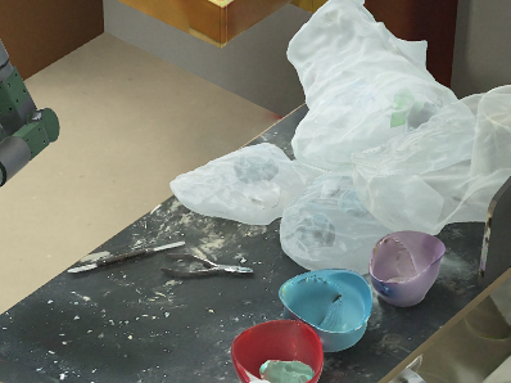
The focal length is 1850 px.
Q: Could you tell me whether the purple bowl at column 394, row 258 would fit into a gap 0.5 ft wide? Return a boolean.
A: true
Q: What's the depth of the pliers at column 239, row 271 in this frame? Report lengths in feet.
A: 9.0
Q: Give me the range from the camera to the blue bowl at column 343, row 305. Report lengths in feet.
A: 8.7
